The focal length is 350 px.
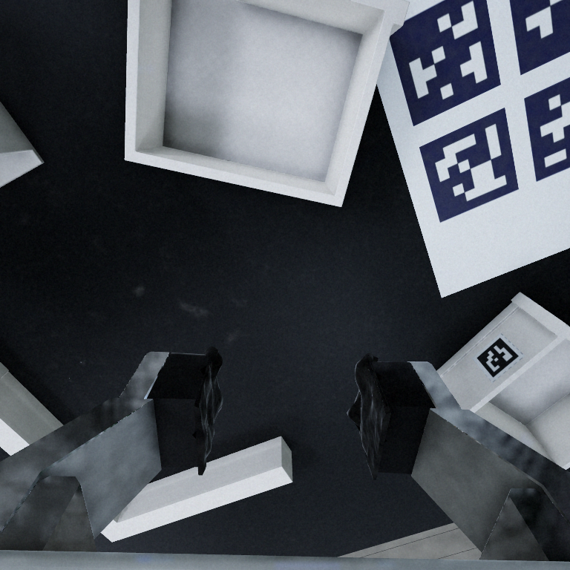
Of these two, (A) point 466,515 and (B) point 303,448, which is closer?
(A) point 466,515

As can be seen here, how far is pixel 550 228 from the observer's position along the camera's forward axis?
218mm

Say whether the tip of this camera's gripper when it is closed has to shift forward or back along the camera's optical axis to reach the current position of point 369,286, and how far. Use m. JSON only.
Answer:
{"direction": "forward", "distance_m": 0.148}

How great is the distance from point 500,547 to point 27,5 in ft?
0.845

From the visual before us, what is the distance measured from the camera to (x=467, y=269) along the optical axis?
8.99 inches

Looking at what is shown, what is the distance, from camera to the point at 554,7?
0.170m

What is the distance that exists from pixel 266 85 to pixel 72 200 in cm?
13.0

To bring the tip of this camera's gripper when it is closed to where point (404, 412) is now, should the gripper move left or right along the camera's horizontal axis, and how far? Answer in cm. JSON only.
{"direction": "right", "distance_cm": 2.2}

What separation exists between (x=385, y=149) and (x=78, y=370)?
0.849ft

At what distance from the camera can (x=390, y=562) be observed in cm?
3.4

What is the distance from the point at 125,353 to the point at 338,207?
7.11 inches

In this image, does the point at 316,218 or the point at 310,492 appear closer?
the point at 316,218

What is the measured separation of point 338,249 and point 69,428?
0.185 metres

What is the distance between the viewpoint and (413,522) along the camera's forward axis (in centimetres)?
34.2

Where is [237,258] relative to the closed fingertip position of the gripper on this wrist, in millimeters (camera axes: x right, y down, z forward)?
(-31, -40, 138)

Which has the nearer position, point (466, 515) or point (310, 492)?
point (466, 515)

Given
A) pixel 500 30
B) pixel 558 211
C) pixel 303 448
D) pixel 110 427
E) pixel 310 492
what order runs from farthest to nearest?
1. pixel 310 492
2. pixel 303 448
3. pixel 558 211
4. pixel 500 30
5. pixel 110 427

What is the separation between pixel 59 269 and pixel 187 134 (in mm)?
121

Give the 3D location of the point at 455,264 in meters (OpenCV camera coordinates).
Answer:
(0.111, -0.013, 0.227)

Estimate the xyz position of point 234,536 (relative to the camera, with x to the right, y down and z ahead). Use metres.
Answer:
(-0.050, 0.249, 0.346)

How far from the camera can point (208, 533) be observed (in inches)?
13.51

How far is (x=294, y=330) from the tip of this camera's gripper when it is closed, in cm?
16.2

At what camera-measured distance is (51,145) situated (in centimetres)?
19.3

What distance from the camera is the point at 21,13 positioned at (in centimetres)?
16.8

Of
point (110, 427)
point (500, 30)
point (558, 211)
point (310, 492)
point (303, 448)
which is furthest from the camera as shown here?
point (310, 492)

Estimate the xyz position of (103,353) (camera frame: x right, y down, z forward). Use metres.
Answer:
(-0.131, 0.049, 0.251)

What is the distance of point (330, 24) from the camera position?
6.59 inches
